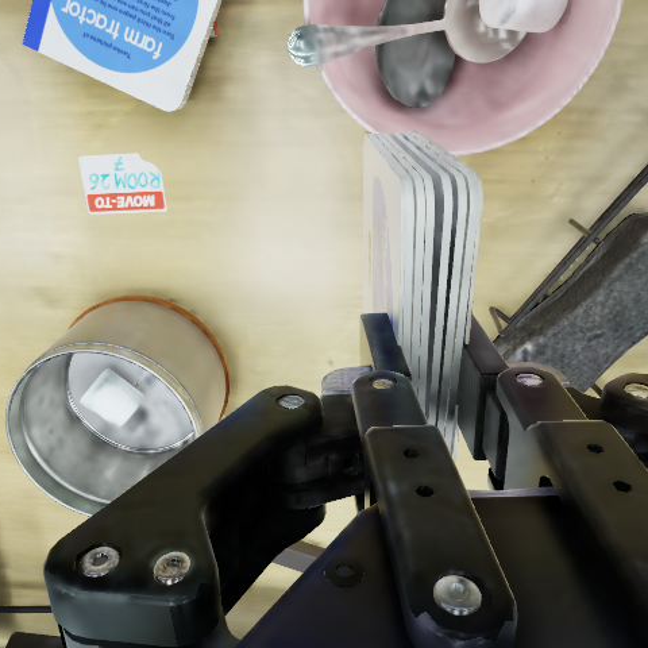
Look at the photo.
gripper advance to level with the metal utensil at pixel [474, 31] (meters):
0.202
horizontal and vertical end effector correction for the metal utensil at pixel [474, 31] (meters):
0.057 right; 0.081 up
wrist-cam vertical offset from the gripper axis to the point at [573, 177] (meters):
0.006 up
